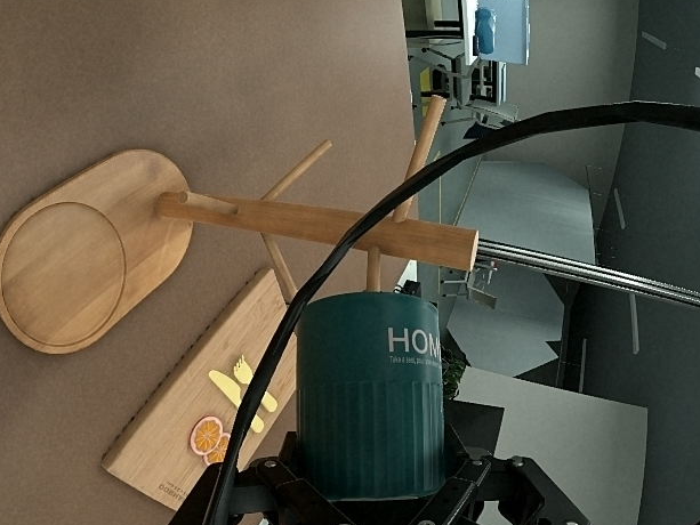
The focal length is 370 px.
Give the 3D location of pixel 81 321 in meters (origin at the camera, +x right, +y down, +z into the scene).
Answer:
(-0.230, 0.048, 0.261)

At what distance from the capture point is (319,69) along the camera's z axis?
1.709ft

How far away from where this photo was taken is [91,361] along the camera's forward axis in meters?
0.282

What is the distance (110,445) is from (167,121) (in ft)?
1.109

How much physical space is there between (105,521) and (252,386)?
1.312ft

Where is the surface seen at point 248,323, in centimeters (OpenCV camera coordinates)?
(-13.2, 7.9, 46.7)

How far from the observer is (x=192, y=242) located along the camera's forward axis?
38.1 centimetres

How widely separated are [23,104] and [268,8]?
0.322m

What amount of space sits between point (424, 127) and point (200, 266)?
0.306 meters

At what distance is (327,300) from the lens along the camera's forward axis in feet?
0.597

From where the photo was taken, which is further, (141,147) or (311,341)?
(141,147)

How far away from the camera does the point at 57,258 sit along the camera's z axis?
0.233 metres

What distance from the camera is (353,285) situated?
2.609ft

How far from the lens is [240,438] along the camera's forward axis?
0.102 metres

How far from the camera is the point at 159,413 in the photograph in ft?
1.132

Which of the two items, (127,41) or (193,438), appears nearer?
(127,41)

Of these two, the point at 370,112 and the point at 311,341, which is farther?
the point at 370,112
